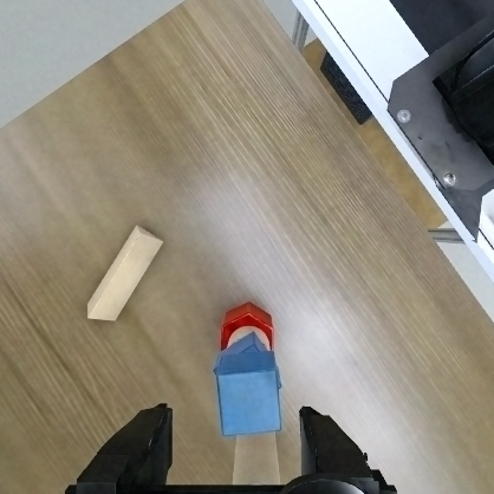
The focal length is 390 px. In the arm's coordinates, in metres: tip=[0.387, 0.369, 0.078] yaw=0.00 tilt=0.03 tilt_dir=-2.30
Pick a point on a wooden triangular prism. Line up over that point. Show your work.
Wooden triangular prism: at (128, 259)
Going straight down, the gripper lands at: (239, 403)
Offset right in the image ~ -0.089 m
Offset up in the image ~ 0.061 m
Image right, in the arm's axes = (cos(yaw), sin(yaw)) = (cos(0.00), sin(0.00)) = (1.000, 0.000)
Image up, in the arm's axes = (-sin(yaw), cos(yaw)) = (0.000, 1.000)
Move = offset right * image right + offset up * image up = -0.089 * (1.000, 0.000) + 0.061 * (0.000, 1.000) = (-0.089, 0.061) m
Goal = tip + move = (0.387, 0.369) + (-0.089, 0.061) = (0.298, 0.430) m
Length of the move = sqrt((-0.089)**2 + 0.061**2) = 0.108 m
Lined up to begin with (within 0.02 m)? 0.108 >= 0.02, so no
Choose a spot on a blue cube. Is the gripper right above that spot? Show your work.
Blue cube: at (247, 414)
Going straight down, the gripper lands at: (239, 403)
Offset right in the image ~ 0.004 m
Offset up in the image ~ -0.005 m
Image right, in the arm's axes = (cos(yaw), sin(yaw)) = (cos(0.00), sin(0.00)) = (1.000, 0.000)
Image up, in the arm's axes = (-sin(yaw), cos(yaw)) = (0.000, 1.000)
Move = offset right * image right + offset up * image up = 0.004 * (1.000, 0.000) + (-0.005) * (0.000, 1.000) = (0.004, -0.005) m
Goal = tip + move = (0.387, 0.369) + (0.004, -0.005) = (0.391, 0.364) m
Length of the move = sqrt(0.004**2 + (-0.005)**2) = 0.006 m
Lined up (within 0.02 m)? 0.006 < 0.02, so yes
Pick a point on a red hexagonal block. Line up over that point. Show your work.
Red hexagonal block: at (241, 316)
Going straight down, the gripper lands at: (239, 403)
Offset right in the image ~ -0.002 m
Offset up in the image ~ 0.023 m
Image right, in the arm's axes = (cos(yaw), sin(yaw)) = (cos(0.00), sin(0.00)) = (1.000, 0.000)
Image up, in the arm's axes = (-sin(yaw), cos(yaw)) = (0.000, 1.000)
Move = offset right * image right + offset up * image up = -0.002 * (1.000, 0.000) + 0.023 * (0.000, 1.000) = (-0.002, 0.023) m
Goal = tip + move = (0.387, 0.369) + (-0.002, 0.023) = (0.385, 0.392) m
Length of the move = sqrt((-0.002)**2 + 0.023**2) = 0.023 m
Lined up to begin with (within 0.02 m)? 0.023 >= 0.02, so no
